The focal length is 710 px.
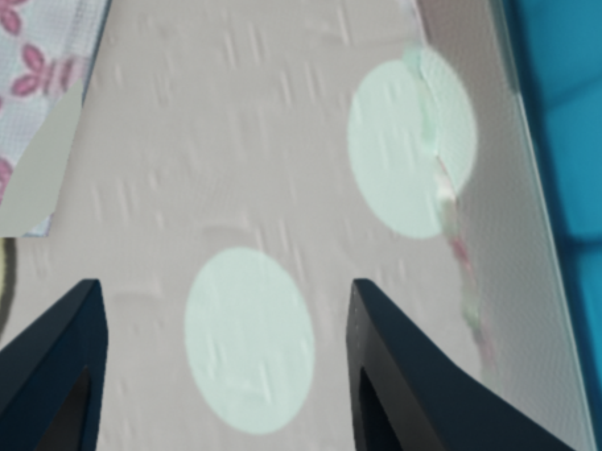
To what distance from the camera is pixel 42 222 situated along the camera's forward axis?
0.23 meters

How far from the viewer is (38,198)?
0.23 meters

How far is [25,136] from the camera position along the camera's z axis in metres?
0.23

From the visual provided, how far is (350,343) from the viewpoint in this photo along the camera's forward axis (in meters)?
0.12

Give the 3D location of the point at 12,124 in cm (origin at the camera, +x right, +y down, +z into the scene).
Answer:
(-9.4, -3.3, 22.6)

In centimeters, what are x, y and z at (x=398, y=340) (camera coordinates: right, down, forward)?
(1.3, 1.5, 9.4)

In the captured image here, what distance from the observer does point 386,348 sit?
9.3 centimetres

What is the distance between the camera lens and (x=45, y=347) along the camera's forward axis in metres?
0.09

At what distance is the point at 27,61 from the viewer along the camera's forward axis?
227mm

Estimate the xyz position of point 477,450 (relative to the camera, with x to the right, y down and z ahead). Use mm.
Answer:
(17, 22, 70)

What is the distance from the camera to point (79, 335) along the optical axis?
101 millimetres

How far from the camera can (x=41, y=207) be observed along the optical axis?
22.6cm
